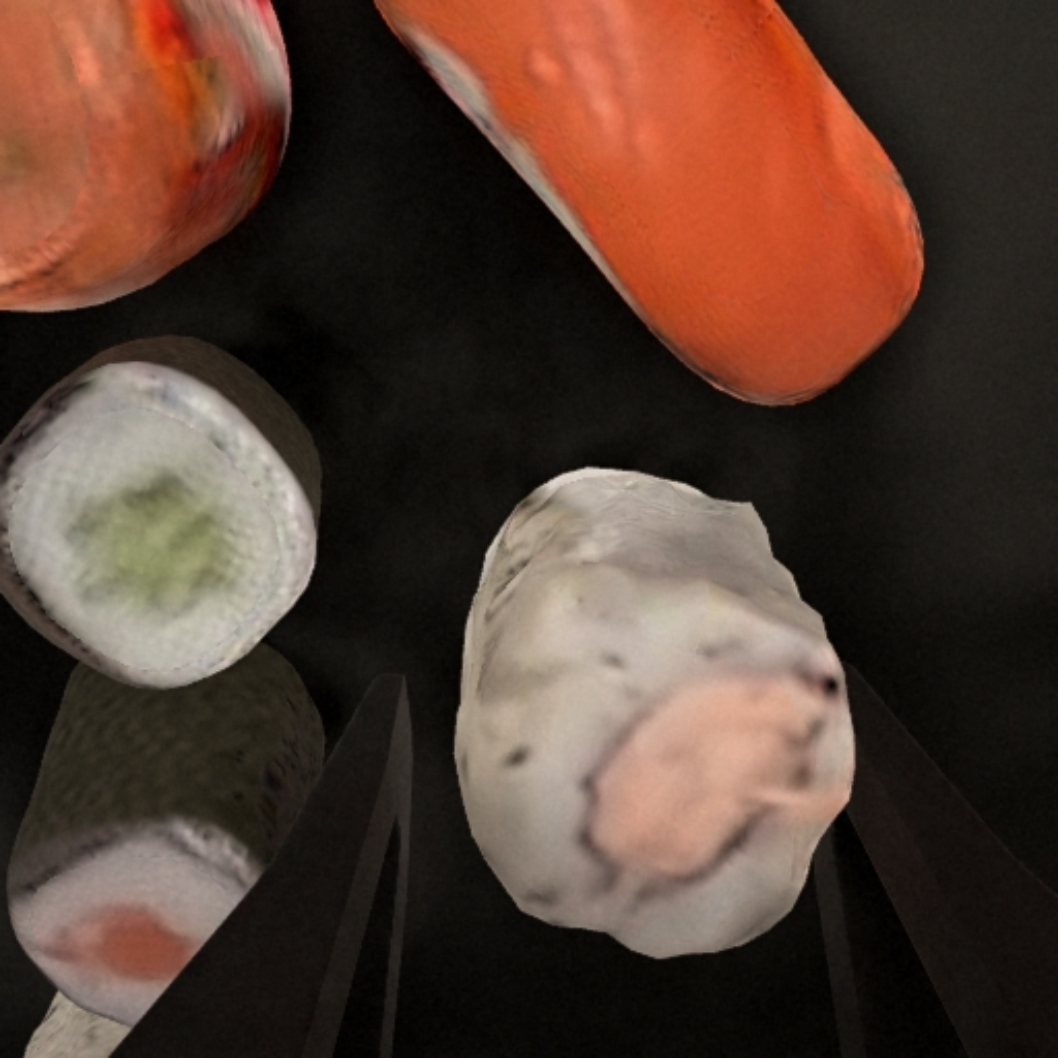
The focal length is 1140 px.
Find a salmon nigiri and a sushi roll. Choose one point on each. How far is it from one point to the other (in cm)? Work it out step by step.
Salmon nigiri: pixel (825, 238), depth ≈ 10.1 cm
Sushi roll: pixel (616, 600), depth ≈ 10.2 cm
Offset across the image ≈ 3.7 cm
Depth offset = 10.2 − 10.1 = 0.1 cm
Straight-line distance = √(offset across the image² + depth offset²) = √(3.7² + 0.1²) = 3.7 cm
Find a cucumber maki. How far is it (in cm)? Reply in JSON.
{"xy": [205, 556], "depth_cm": 10.3}
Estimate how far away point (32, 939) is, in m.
0.13
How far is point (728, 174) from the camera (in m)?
0.10
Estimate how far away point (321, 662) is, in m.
0.15
